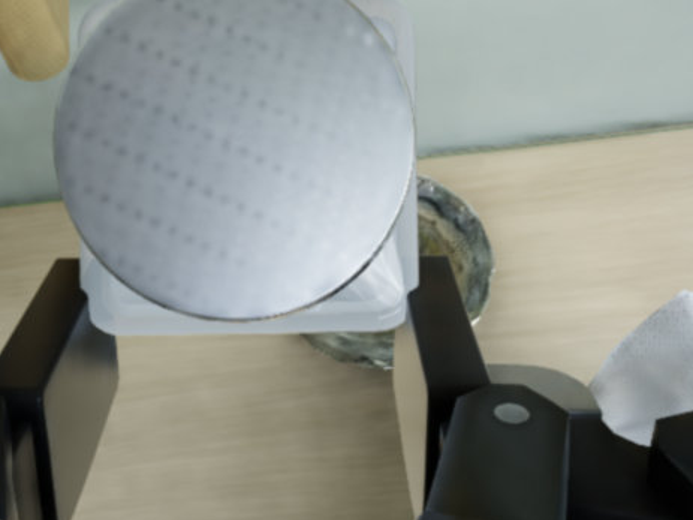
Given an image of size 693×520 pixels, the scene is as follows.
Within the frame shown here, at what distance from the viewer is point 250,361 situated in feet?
1.327

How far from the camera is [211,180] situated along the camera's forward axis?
0.104m

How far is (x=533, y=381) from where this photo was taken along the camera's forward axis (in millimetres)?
111

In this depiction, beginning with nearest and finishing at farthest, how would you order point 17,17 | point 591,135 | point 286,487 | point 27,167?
point 17,17 < point 286,487 < point 27,167 < point 591,135

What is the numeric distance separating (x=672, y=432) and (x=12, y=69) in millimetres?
189

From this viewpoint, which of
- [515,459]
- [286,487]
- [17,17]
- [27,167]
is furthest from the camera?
[27,167]

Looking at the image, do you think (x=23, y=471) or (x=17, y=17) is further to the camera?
(x=17, y=17)

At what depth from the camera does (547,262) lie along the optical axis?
1.393 ft

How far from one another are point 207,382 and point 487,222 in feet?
0.466

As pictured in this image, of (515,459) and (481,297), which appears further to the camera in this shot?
(481,297)

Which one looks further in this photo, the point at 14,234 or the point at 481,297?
the point at 14,234

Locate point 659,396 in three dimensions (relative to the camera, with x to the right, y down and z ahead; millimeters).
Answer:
(79, 34, 247)

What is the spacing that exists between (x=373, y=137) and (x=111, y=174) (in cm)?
2.8

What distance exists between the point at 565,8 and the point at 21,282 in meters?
0.257

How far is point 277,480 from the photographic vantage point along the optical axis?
38.1cm

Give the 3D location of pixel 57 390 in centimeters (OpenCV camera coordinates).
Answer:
(-3.3, 1.5, 10.9)

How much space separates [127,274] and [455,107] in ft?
1.131

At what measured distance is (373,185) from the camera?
105mm

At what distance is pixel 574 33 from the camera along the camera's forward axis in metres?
0.401

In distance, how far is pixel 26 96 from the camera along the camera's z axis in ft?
1.270

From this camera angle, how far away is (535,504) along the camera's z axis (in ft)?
0.272

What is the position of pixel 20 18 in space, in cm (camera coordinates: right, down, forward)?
(-7.3, -5.4, 21.5)

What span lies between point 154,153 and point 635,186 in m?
0.371
